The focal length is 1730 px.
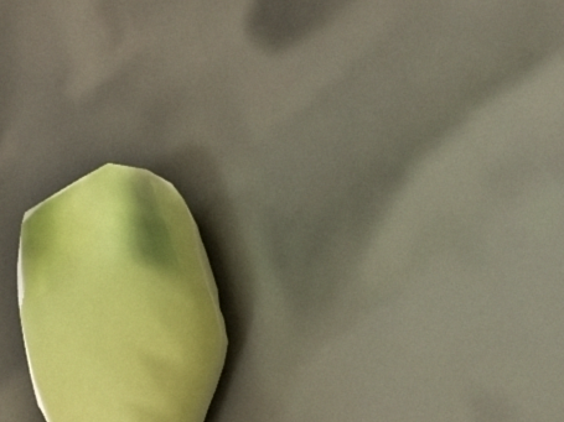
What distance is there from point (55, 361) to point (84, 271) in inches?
0.42

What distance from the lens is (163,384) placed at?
0.616ft

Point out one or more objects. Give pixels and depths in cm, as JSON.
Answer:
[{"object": "yellow-green chunk", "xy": [134, 236], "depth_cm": 19.1}]

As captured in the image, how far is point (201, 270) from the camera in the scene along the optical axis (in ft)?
0.640

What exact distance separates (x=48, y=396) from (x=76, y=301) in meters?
0.012

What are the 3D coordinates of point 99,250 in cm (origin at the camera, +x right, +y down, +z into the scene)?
(-2.0, 0.4, 19.0)

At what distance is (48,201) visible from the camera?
0.196 meters

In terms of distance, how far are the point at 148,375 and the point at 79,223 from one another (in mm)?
19

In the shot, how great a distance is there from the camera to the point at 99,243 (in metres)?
0.191

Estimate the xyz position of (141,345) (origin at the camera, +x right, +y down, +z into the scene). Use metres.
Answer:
(-0.015, 0.015, 0.188)

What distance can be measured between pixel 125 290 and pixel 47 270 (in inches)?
0.41

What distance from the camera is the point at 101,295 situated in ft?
0.621

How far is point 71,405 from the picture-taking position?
0.626 ft

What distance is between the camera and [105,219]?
191mm

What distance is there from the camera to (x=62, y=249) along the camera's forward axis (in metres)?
0.192
